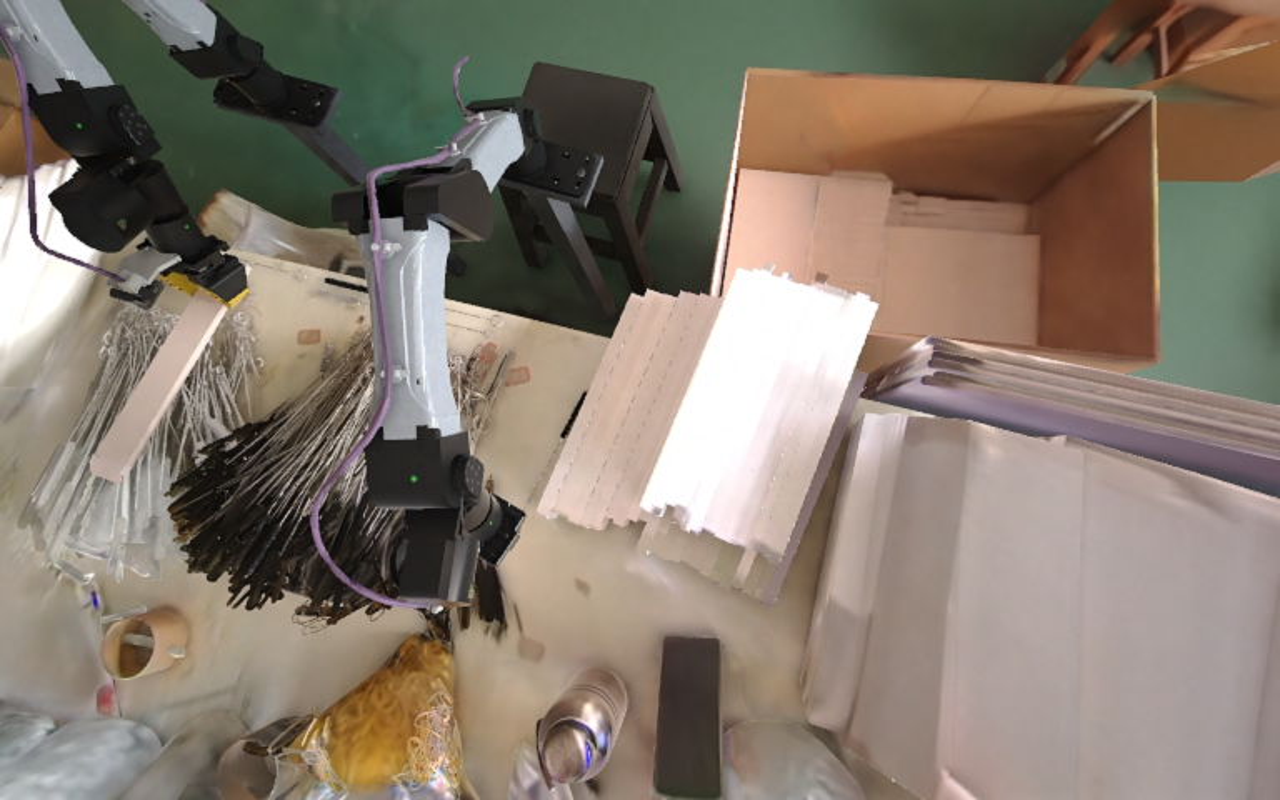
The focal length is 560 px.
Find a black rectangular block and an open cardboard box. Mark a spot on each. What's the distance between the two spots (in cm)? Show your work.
Black rectangular block: at (687, 740), depth ≈ 63.4 cm
Open cardboard box: at (1092, 209), depth ≈ 93.3 cm
Offset across the image ≈ 99.4 cm
Depth offset = 93.3 - 63.4 = 29.9 cm
Distance = √(offset across the image² + depth offset²) = √(99.4² + 29.9²) = 103.8 cm
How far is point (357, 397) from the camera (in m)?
0.734
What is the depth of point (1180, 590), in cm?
51.7
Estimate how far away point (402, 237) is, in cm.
44.8
